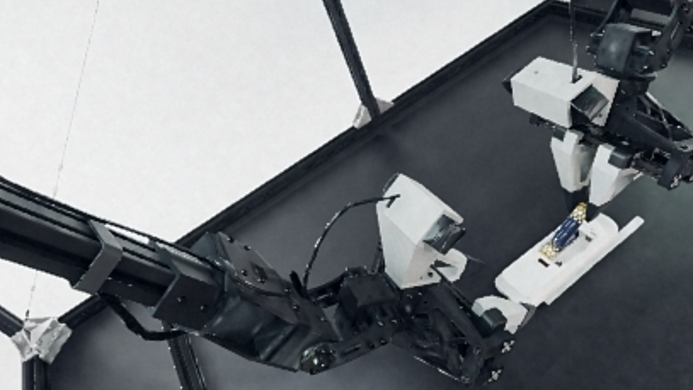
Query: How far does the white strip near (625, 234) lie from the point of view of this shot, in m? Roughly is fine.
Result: 0.53 m
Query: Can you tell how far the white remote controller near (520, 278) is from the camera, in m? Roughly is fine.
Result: 0.51 m
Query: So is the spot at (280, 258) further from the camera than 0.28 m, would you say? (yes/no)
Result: yes
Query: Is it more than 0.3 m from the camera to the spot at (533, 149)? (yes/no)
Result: yes
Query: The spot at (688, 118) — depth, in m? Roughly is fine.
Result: 0.61 m
